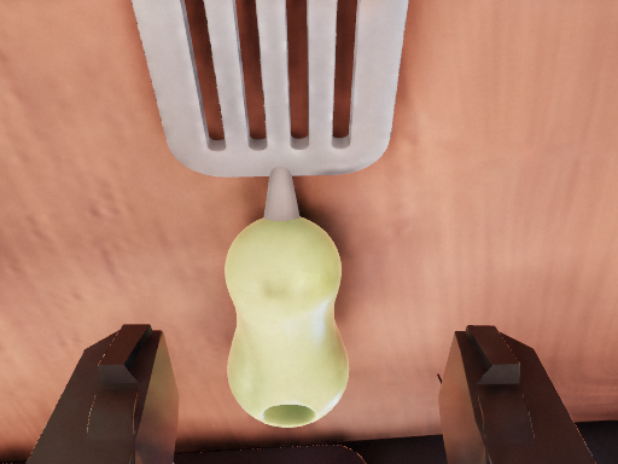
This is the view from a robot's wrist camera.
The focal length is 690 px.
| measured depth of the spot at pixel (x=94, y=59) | 9.5cm |
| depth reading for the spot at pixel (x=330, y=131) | 9.9cm |
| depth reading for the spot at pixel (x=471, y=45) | 9.5cm |
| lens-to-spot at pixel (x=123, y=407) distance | 9.5cm |
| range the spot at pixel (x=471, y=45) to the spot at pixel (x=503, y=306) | 6.0cm |
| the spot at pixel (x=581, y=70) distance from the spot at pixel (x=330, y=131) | 3.7cm |
